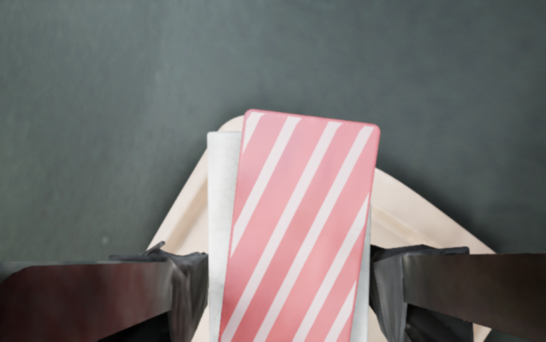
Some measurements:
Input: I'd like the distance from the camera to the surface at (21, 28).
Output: 19.6 cm
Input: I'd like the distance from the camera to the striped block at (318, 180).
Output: 8.1 cm
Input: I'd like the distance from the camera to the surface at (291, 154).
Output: 8.1 cm
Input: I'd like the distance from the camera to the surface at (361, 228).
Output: 8.2 cm
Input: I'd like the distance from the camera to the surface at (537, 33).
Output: 18.7 cm
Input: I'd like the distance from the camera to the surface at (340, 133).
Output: 8.0 cm
